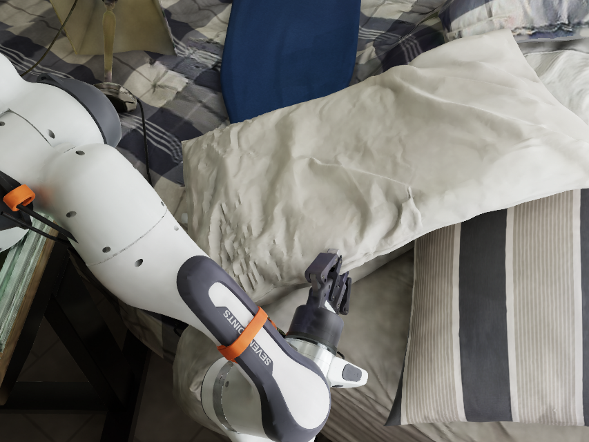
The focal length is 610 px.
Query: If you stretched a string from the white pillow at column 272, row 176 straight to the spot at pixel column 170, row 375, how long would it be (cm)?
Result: 93.7cm
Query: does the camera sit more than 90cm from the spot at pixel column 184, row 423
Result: yes
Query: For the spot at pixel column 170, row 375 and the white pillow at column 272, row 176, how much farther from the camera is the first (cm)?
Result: 70.8cm
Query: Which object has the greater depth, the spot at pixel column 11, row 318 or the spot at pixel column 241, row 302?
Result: the spot at pixel column 11, row 318
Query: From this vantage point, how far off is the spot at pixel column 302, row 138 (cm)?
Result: 110.4cm
